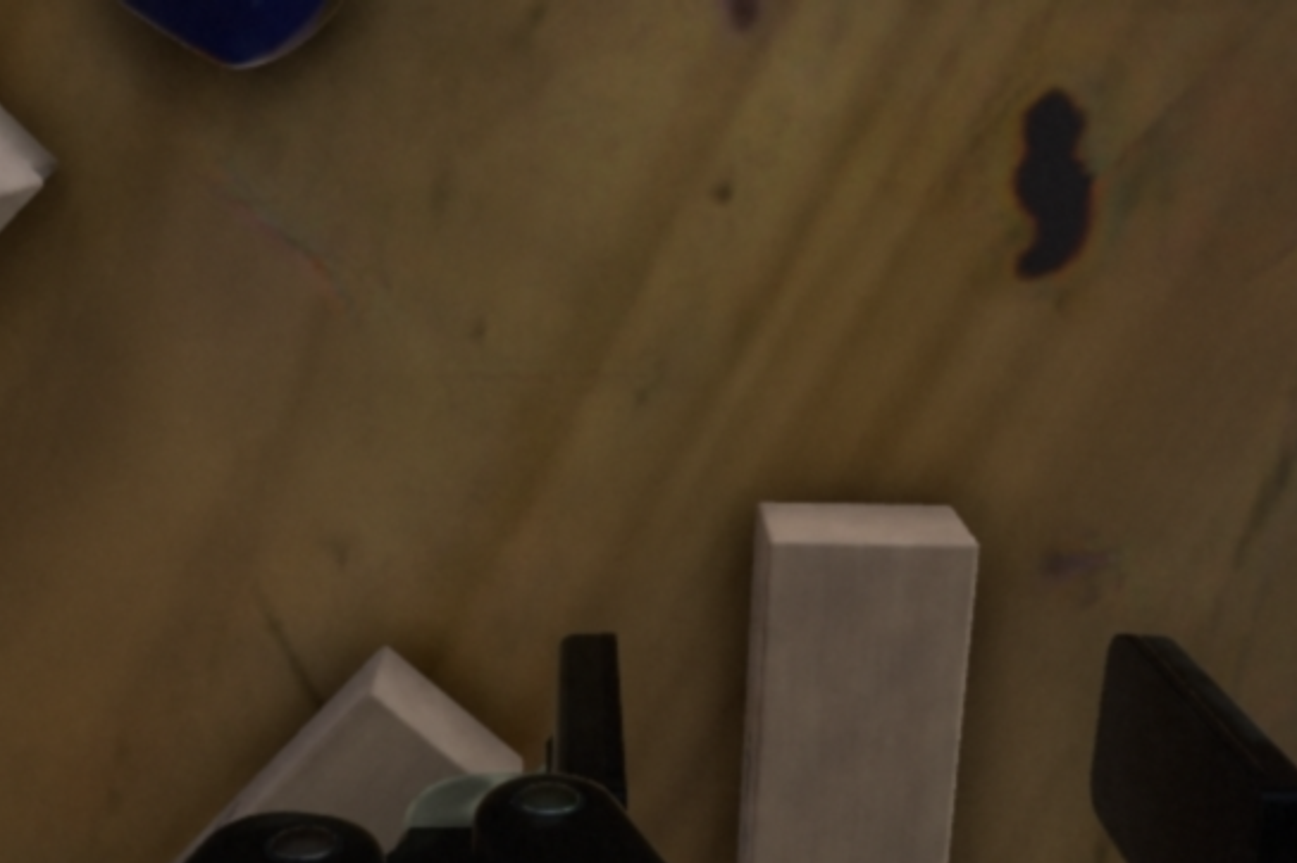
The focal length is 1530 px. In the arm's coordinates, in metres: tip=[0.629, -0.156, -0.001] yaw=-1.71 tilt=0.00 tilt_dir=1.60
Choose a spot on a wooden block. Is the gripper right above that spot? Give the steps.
Wooden block: pixel (900, 652)
Spot straight below the gripper: (832, 641)
Offset right in the image ~ 0.008 m
Offset up in the image ~ -0.001 m
Image right, in the arm's axes = (cos(yaw), sin(yaw)) = (cos(-1.71), sin(-1.71)) = (-0.139, -0.990)
Image up, in the arm's axes = (-sin(yaw), cos(yaw)) = (0.990, -0.139)
Move = offset right * image right + offset up * image up = 0.008 * (-0.139, -0.990) + (-0.001) * (0.990, -0.139) = (-0.002, -0.008) m
Target = tip + move = (0.629, -0.156) + (-0.002, -0.008) = (0.627, -0.164) m
Distance to move = sqrt((-0.002)**2 + (-0.008)**2) = 0.008 m
Lined up (within 0.02 m)? 0.008 < 0.02, so yes
